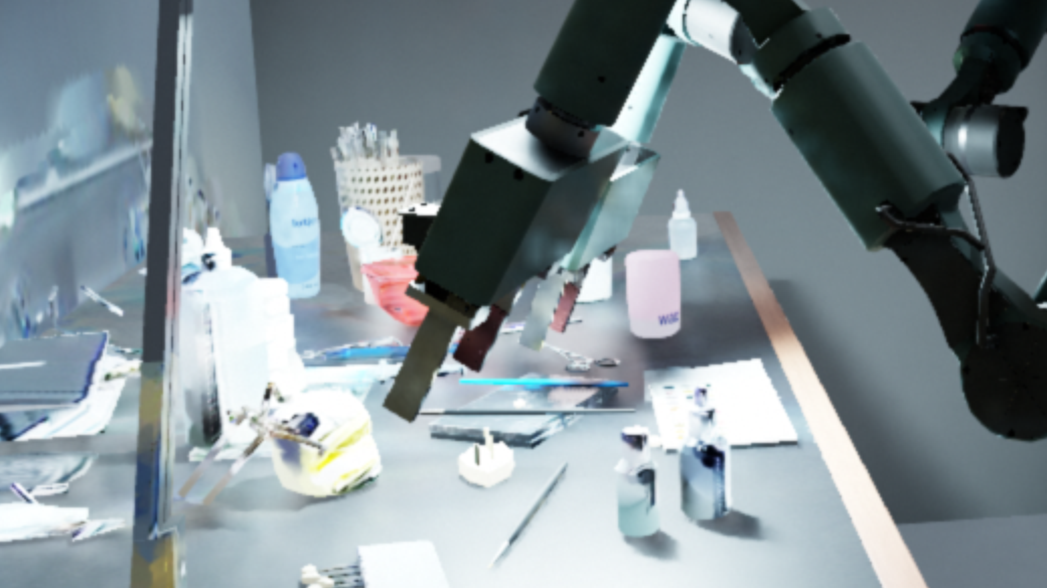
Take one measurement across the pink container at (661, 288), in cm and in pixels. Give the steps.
Physical span ≈ 7.9 cm
Edges: (653, 249), (653, 337)
Span in pixels = 337 - 249 = 88 px
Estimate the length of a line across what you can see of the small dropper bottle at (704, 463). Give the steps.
Physical span ≈ 5.5 cm
Edges: (704, 429), (704, 519)
Span in pixels = 519 - 429 = 90 px
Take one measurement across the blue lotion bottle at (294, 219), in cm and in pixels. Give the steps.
Physical span ≈ 14.2 cm
Edges: (288, 161), (302, 297)
Span in pixels = √((302 - 288)² + (297 - 161)²) = 137 px
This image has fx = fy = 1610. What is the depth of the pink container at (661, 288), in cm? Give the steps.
Distance from the camera = focal length × physical span / span in pixels = 1610 × 7.9 / 88 = 144.5 cm
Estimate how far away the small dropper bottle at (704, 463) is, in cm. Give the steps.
Distance from the camera = focal length × physical span / span in pixels = 1610 × 5.5 / 90 = 98.4 cm
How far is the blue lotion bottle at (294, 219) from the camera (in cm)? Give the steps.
Distance from the camera = focal length × physical span / span in pixels = 1610 × 14.2 / 137 = 166.9 cm
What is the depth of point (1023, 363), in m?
0.754
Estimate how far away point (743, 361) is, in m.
1.331
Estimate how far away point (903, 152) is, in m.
0.773
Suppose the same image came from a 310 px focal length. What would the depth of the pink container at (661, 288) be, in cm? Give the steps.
Distance from the camera = focal length × physical span / span in pixels = 310 × 7.9 / 88 = 27.8 cm
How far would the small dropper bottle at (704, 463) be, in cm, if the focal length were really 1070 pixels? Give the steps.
Distance from the camera = focal length × physical span / span in pixels = 1070 × 5.5 / 90 = 65.4 cm
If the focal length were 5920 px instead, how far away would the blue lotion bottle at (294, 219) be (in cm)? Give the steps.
Distance from the camera = focal length × physical span / span in pixels = 5920 × 14.2 / 137 = 613.6 cm
